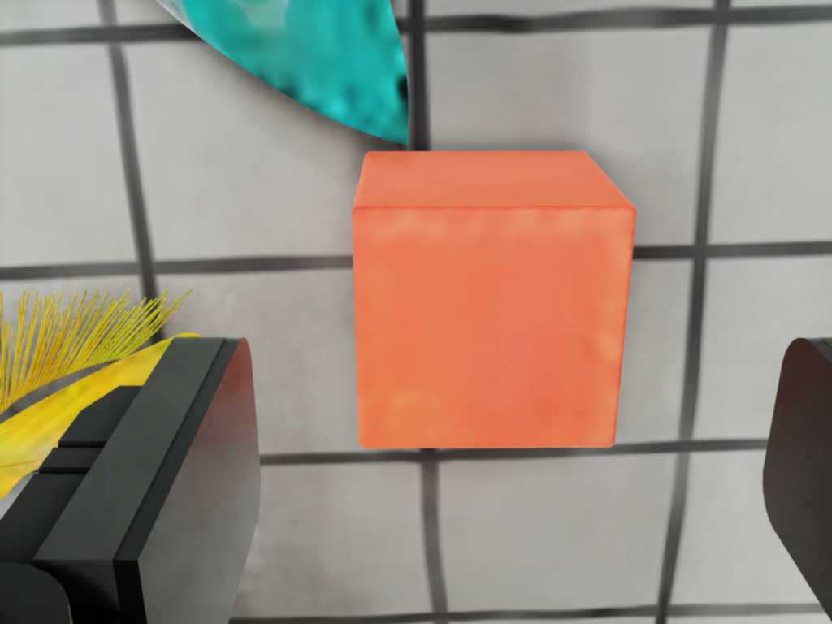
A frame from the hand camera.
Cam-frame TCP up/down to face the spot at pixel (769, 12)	up
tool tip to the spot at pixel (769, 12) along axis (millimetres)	64
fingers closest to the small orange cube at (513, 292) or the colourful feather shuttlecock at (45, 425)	small orange cube
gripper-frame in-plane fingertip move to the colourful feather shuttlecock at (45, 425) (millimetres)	left by 68 / down by 23
